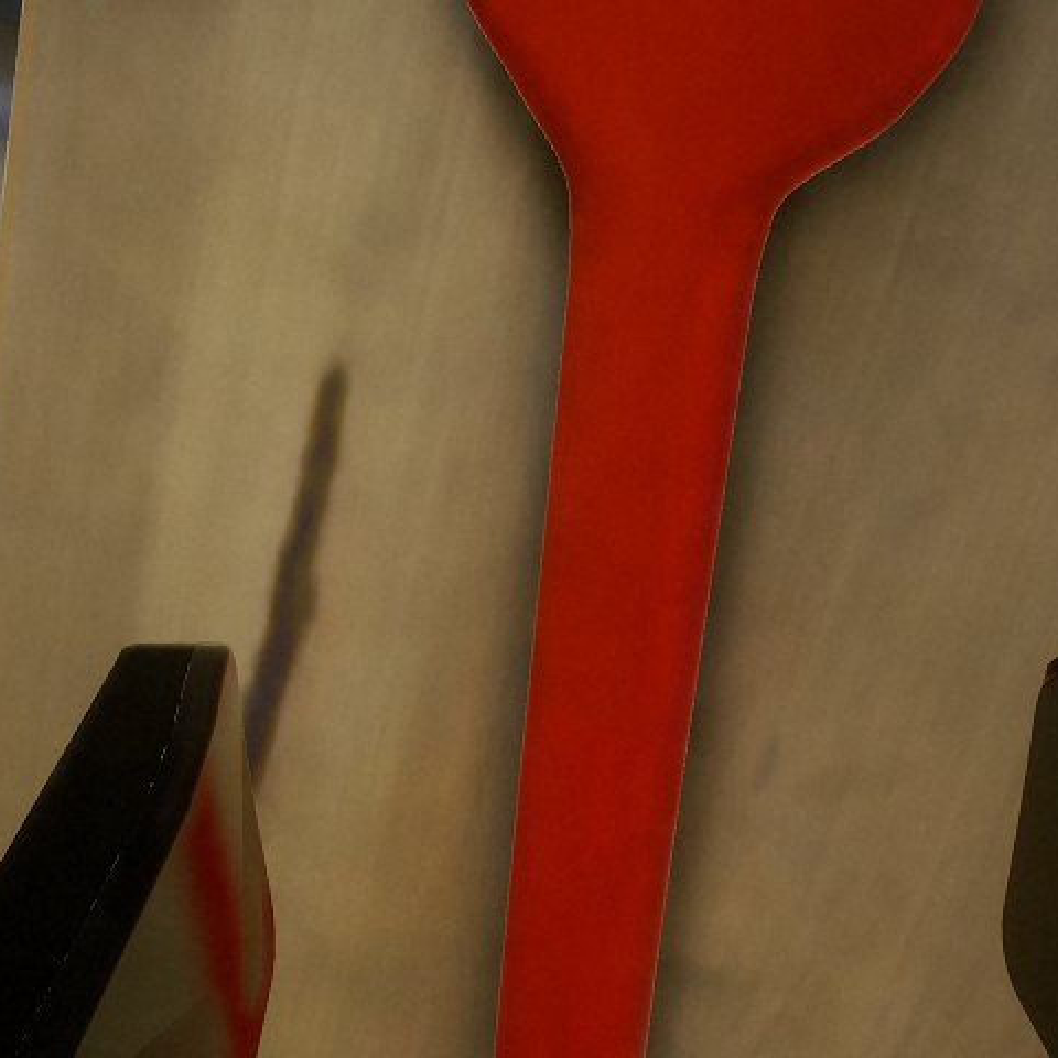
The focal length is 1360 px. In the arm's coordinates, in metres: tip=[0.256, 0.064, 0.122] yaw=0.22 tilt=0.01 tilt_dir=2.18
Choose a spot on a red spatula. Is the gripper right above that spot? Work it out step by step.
Red spatula: at (715, 80)
Spot straight below the gripper: (563, 409)
Gap right in the picture ~ 0.015 m
Gap up in the picture ~ 0.037 m
Picture right, in the arm's axes = (cos(yaw), sin(yaw)) = (cos(0.22), sin(0.22)) = (0.976, 0.218)
Picture up, in the arm's axes = (-sin(yaw), cos(yaw)) = (-0.218, 0.976)
Move = gap right * picture right + gap up * picture up = 0.015 * (0.976, 0.218) + 0.037 * (-0.218, 0.976) = (0.007, 0.039) m
Goal = tip + move = (0.256, 0.064) + (0.007, 0.039) = (0.263, 0.103) m
Distance to move = sqrt(0.007**2 + 0.039**2) = 0.040 m
Lined up (within 0.02 m)? 0.040 >= 0.02, so no
